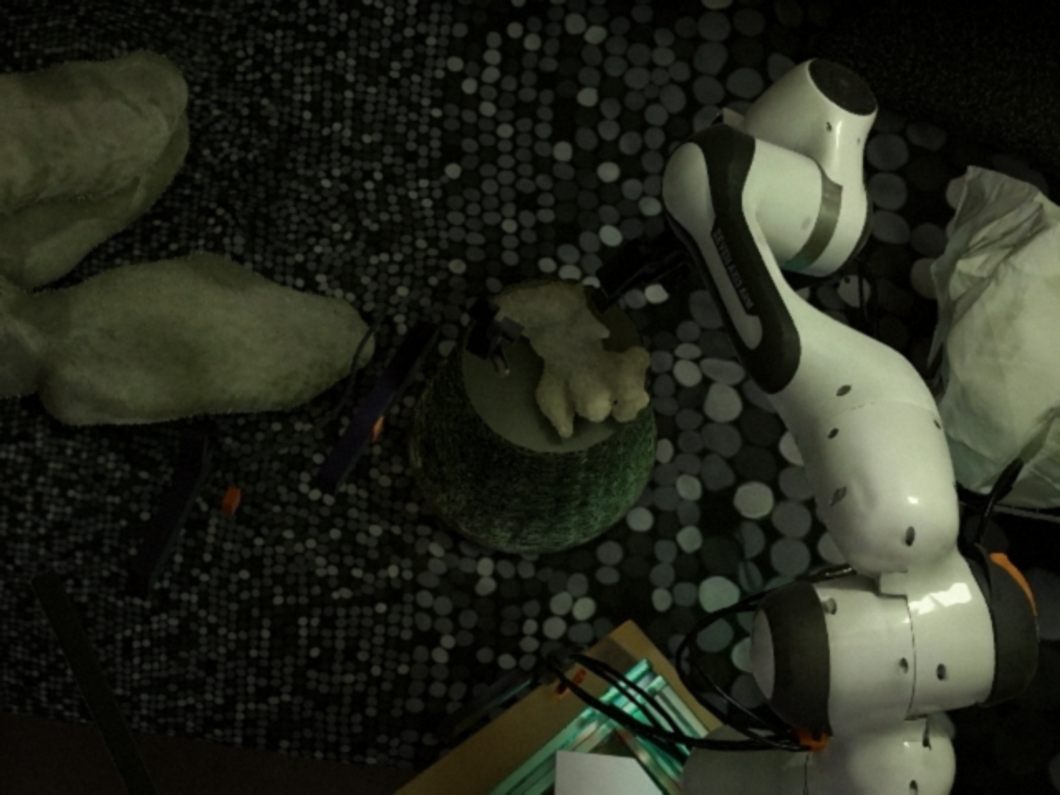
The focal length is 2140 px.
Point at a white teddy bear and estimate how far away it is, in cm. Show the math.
Location: (590, 391)
Endpoints: (544, 285), (611, 413)
Size in pixels = sqrt((611 - 544)^2 + (413 - 285)^2) = 144 px
Actual size: about 14.3 cm
Depth = focal length * actual size / size in pixels = 2140 * 14.3 / 144 = 212.5 cm
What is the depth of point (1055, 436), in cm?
208.4
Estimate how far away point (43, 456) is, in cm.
238.2
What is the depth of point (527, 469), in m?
2.19
